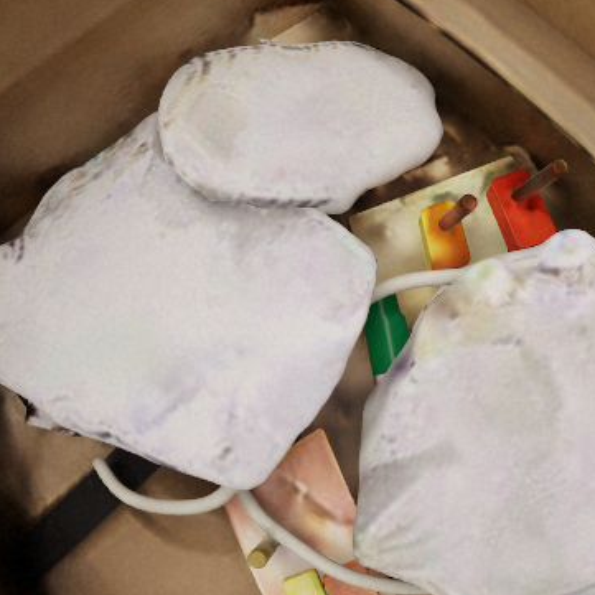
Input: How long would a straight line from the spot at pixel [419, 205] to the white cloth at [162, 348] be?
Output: Around 14 centimeters
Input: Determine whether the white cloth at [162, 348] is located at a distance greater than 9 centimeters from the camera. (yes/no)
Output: Yes
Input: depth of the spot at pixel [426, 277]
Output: Around 21 centimeters
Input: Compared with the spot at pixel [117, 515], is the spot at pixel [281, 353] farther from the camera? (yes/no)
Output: No
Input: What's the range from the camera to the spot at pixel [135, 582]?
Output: Around 23 centimeters
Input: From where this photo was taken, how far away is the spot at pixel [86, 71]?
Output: Around 24 centimeters
